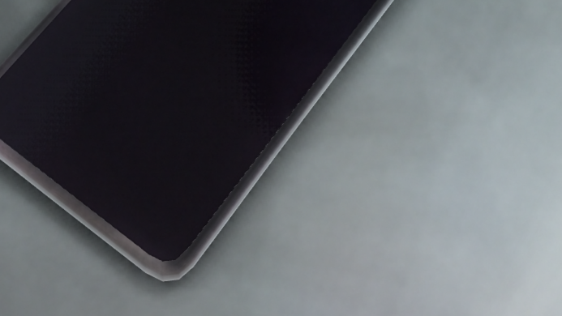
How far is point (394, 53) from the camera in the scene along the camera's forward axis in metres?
0.321

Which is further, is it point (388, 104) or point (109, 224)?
point (388, 104)

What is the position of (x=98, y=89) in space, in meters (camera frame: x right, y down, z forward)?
(-0.048, -0.018, 0.293)

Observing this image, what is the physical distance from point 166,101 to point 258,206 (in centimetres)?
3.7

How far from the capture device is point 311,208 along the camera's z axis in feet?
0.988

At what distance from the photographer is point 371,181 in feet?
1.004

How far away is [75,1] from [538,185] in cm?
13.9

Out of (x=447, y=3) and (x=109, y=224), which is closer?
(x=109, y=224)

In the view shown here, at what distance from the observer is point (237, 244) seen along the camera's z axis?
295 millimetres

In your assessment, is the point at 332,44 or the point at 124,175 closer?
the point at 124,175

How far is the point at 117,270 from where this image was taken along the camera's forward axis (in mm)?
289

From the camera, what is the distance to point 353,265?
297mm

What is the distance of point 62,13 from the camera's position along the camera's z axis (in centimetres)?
30.0

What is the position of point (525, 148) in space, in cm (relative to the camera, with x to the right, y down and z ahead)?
(7.0, -0.3, 31.5)

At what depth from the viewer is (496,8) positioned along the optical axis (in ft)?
1.083

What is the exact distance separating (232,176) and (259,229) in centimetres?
1.8
